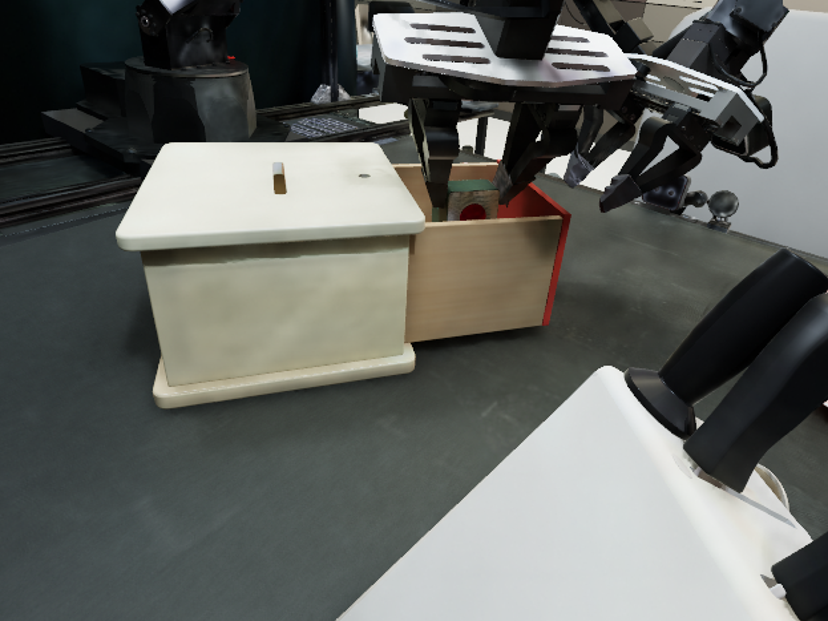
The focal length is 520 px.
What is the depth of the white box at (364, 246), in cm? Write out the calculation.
Actual size ~ 24.5 cm
Edges: (146, 279), (571, 216)
Size in pixels = sqrt((571 - 146)**2 + (279 - 216)**2) = 430 px
Depth = focal length * actual size / size in pixels = 520 * 24.5 / 430 = 29.6 cm
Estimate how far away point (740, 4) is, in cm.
38.0
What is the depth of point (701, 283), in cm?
48.4
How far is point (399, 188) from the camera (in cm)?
32.8
